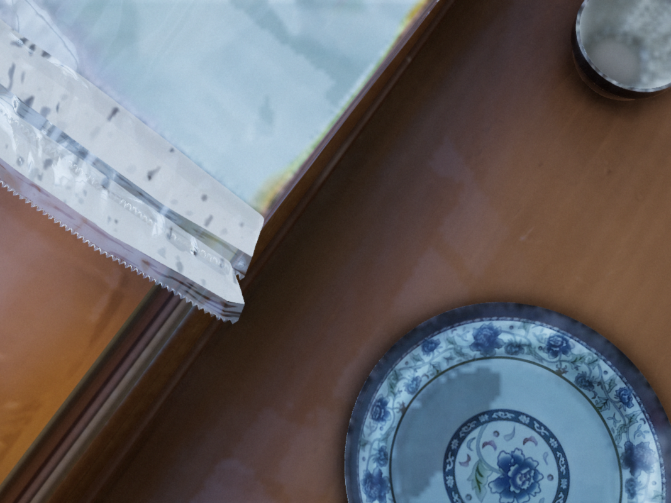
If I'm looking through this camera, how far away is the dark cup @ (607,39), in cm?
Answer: 59
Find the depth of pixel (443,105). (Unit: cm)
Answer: 57
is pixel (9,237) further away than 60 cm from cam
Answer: No.
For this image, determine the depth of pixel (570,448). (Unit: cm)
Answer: 52
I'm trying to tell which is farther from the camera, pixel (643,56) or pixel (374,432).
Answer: pixel (643,56)
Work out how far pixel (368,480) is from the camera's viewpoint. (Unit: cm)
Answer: 49
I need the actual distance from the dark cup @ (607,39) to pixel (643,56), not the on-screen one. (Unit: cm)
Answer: 2
